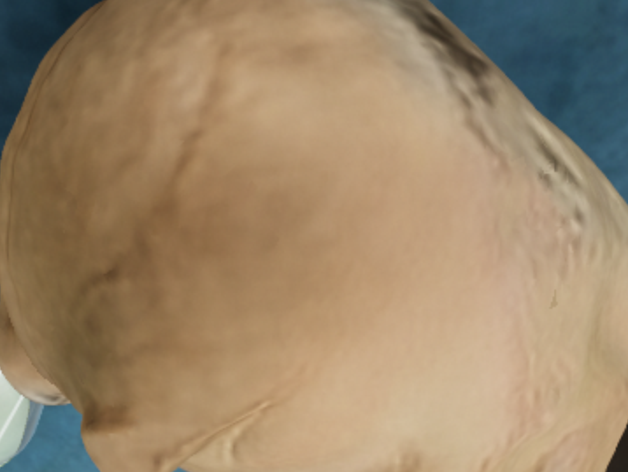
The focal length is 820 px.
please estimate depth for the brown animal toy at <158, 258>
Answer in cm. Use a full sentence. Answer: The brown animal toy at <158, 258> appears at a camera distance of 14.6 centimeters.
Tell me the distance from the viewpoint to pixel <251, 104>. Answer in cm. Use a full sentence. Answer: Pixel <251, 104> is at a depth of 15.0 centimeters.
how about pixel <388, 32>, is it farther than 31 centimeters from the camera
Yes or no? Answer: No.
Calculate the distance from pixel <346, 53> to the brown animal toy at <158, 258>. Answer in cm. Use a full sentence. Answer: The 3D distance between pixel <346, 53> and the brown animal toy at <158, 258> comes to 5.2 centimeters.
